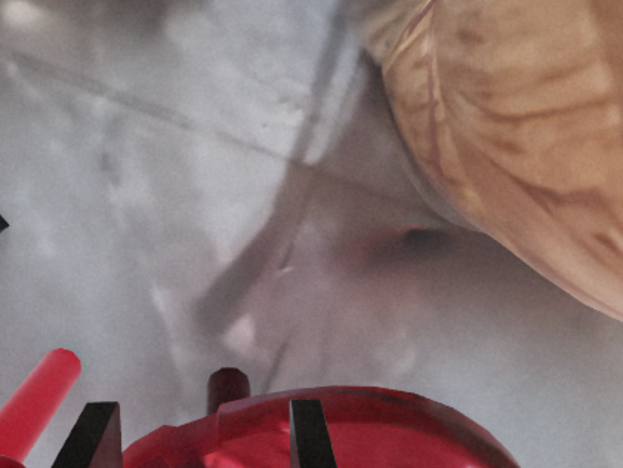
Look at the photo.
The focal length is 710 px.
Let me know the depth of the point at (345, 409). Give it in m. Leave out the unit.
0.473

Please compute the straight-line distance between the point at (91, 425) and the point at (564, 104). Give it in m. Leave out the unit.
0.203

For this image, determine the depth of the point at (218, 433). Give it in m. Leave out the unit.
0.468

the point at (91, 425) vs the point at (523, 187), which is further away
point at (523, 187)

Of the two, the point at (564, 104) and the point at (270, 455), which is closest to the camera?
point at (564, 104)

camera to the point at (441, 82) distance pls
Give it in m. Leave out the unit.
0.434

